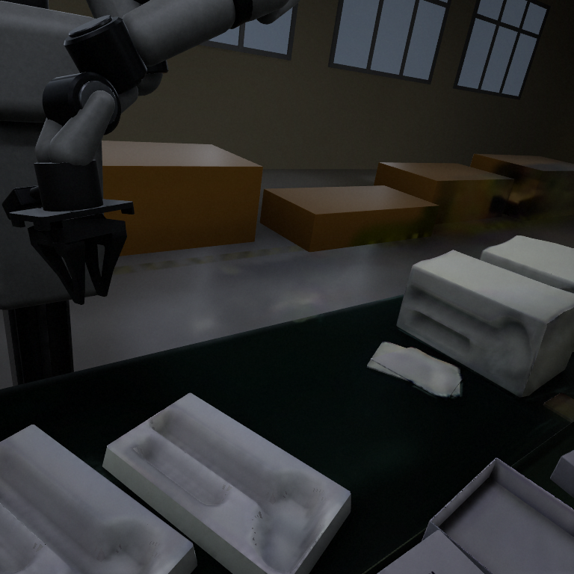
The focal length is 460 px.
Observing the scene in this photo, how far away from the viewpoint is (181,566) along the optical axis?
0.30 meters

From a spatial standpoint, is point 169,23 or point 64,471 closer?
point 64,471

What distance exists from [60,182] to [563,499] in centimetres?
53.4

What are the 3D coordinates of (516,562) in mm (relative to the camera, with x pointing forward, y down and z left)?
(332, 199, -166)

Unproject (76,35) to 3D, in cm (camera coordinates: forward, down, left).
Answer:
(44.3, -24.3, 20.3)

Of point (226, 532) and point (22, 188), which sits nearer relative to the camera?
point (226, 532)

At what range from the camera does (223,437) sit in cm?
39.4

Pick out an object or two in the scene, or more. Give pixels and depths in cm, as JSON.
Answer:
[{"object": "white paper slip", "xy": [430, 374], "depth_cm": 56.0}, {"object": "white moulded tray", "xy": [229, 494], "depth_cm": 34.5}]

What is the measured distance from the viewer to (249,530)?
320 mm

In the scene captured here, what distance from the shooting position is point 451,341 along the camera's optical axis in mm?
610

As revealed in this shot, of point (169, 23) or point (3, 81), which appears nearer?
point (169, 23)

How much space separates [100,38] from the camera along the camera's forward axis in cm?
43.9

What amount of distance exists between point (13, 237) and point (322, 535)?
0.58 metres

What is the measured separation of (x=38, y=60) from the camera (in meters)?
0.56

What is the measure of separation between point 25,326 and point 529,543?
824 mm

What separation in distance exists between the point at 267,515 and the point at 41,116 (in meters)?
0.55

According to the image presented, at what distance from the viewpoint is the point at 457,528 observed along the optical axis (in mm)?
350

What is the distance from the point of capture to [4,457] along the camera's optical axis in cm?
35.3
